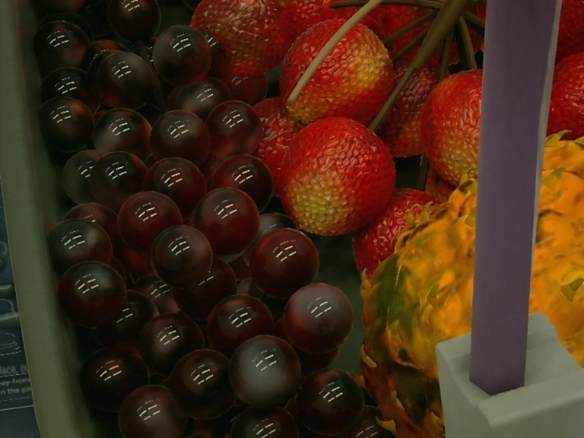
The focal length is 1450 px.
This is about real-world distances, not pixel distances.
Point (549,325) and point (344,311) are 22.2 cm apart.
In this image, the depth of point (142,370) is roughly 44.2 cm.
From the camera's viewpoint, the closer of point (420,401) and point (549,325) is point (549,325).
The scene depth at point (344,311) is 40.1 cm.
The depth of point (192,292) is 42.9 cm.
